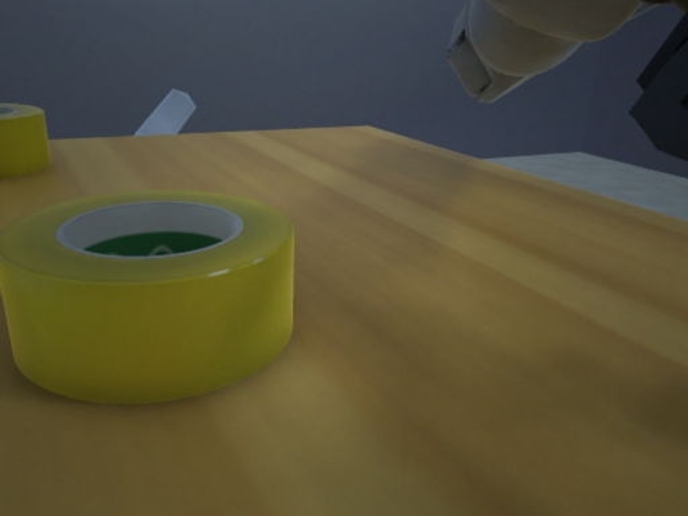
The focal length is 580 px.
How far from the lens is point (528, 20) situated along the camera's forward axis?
40.0 cm

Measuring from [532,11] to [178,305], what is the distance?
0.985 feet

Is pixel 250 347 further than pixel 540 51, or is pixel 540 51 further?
pixel 540 51

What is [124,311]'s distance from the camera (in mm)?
215

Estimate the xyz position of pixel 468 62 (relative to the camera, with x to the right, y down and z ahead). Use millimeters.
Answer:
(140, -220, 655)

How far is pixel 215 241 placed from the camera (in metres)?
0.307

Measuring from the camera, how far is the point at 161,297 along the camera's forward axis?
0.709 feet

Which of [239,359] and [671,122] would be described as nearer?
[671,122]

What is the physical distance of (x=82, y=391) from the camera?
0.228 m

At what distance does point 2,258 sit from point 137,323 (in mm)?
62

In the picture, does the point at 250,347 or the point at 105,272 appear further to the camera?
the point at 250,347

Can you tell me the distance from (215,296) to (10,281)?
0.080 metres

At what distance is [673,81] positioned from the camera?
17.1cm

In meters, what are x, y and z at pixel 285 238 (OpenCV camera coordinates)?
(-0.026, -0.009, 0.262)

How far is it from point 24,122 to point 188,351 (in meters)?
0.420

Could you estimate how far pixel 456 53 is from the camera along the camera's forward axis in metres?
0.662

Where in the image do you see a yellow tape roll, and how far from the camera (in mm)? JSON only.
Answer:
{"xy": [188, 332], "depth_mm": 225}

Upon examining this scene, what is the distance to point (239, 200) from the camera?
31.5 centimetres
